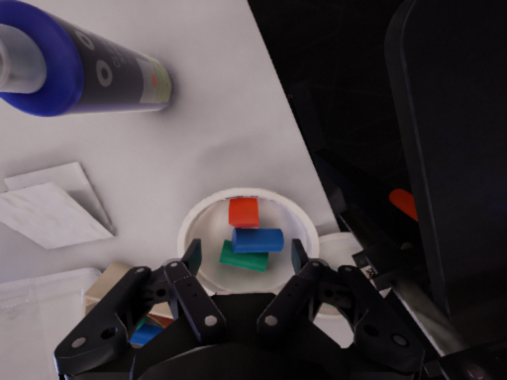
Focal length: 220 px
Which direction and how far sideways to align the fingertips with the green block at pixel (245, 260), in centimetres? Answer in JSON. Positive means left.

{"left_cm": 0.5}

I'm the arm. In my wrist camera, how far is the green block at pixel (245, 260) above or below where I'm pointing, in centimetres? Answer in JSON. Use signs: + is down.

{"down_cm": 5.4}

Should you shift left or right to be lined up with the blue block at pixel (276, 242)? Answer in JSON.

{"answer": "right"}

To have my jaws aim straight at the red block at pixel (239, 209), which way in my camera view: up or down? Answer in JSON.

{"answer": "up"}

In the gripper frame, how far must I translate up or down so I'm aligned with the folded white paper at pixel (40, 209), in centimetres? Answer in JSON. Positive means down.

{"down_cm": -1.2}

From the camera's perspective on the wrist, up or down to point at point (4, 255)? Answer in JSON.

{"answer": "down"}

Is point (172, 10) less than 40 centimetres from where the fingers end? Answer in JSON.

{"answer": true}

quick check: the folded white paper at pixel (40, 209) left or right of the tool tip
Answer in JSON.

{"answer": "left"}

